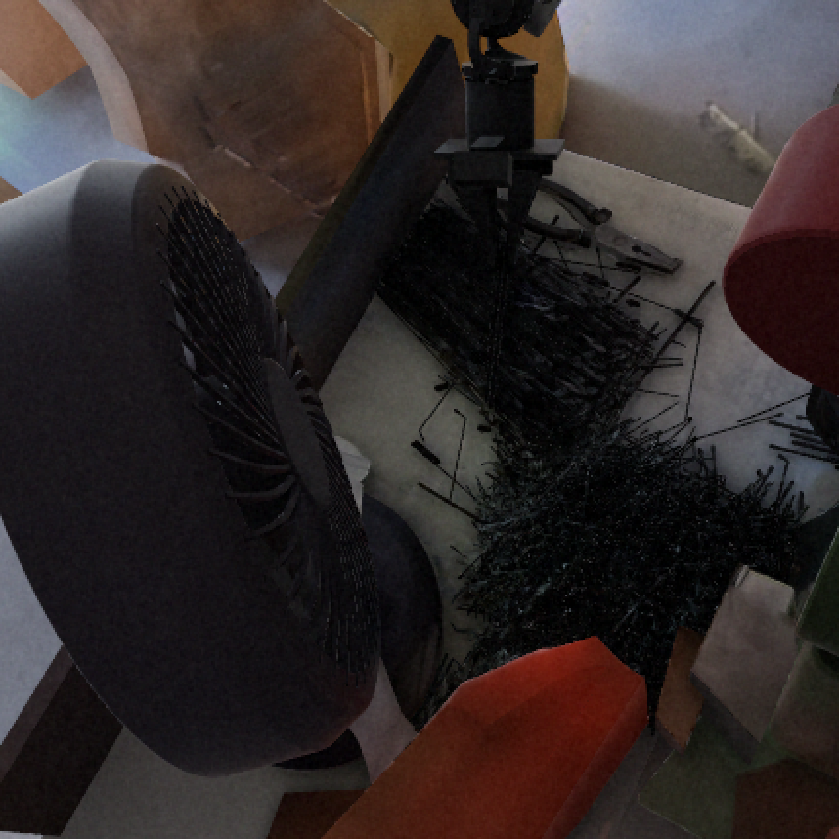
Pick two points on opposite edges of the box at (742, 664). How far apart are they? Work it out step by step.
True span ≈ 11.4 cm
Opposite edges: (715, 727), (779, 581)
Span in pixels = √((779 - 715)² + (727 - 581)²) = 159 px
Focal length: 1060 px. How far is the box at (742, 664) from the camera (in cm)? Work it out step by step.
Depth = focal length · true span / span in pixels = 1060 · 11.4 / 159 = 76.0 cm
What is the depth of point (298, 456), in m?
0.597
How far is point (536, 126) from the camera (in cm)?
186.4
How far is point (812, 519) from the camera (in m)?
0.821
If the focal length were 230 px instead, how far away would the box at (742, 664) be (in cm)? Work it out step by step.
Depth = focal length · true span / span in pixels = 230 · 11.4 / 159 = 16.5 cm
